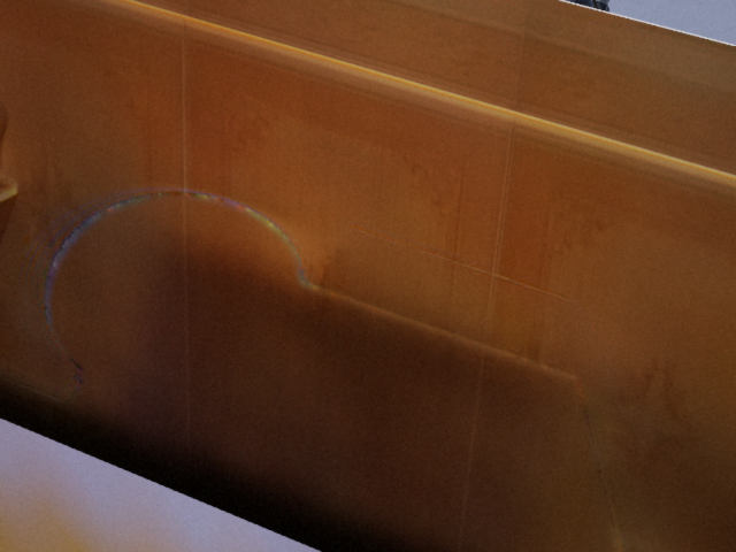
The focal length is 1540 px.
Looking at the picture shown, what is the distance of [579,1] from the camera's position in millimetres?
2415
